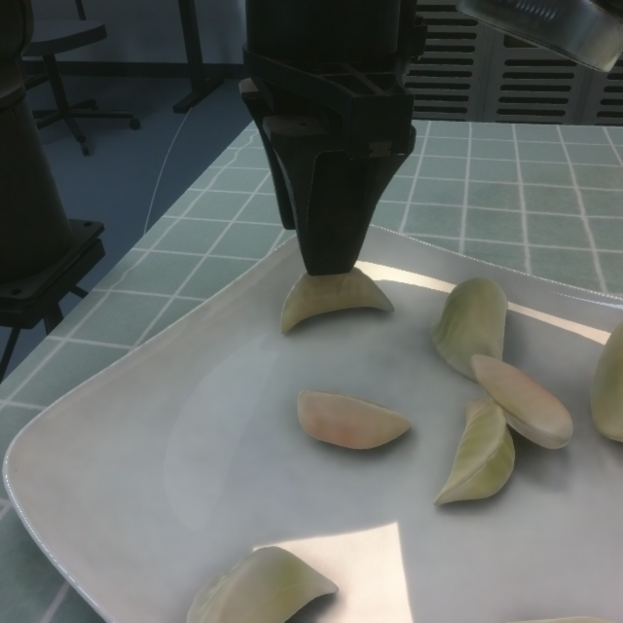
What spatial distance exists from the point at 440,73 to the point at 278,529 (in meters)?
0.721

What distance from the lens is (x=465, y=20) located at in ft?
2.386

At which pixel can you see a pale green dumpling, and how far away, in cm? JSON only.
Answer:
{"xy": [268, 591], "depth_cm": 16.0}

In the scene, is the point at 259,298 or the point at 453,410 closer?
the point at 453,410

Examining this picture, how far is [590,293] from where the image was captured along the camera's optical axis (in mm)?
276

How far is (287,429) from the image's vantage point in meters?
0.233

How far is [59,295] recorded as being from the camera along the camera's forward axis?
0.319 m

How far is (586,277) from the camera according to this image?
324mm

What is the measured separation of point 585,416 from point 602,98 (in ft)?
2.139

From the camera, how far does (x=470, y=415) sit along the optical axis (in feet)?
0.742

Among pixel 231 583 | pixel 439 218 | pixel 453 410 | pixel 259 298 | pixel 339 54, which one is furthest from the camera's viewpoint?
pixel 439 218

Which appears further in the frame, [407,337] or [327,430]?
[407,337]

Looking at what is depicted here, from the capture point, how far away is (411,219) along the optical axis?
38.7cm

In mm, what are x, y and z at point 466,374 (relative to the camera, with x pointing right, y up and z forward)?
(68, -28, 251)

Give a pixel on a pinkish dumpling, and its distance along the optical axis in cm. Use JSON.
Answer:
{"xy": [516, 392], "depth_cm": 21.4}

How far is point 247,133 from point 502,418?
415 mm

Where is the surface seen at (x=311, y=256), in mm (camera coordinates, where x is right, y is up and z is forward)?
(0, 24, 248)

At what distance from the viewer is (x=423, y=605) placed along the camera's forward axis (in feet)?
0.573

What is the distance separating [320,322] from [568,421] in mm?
127
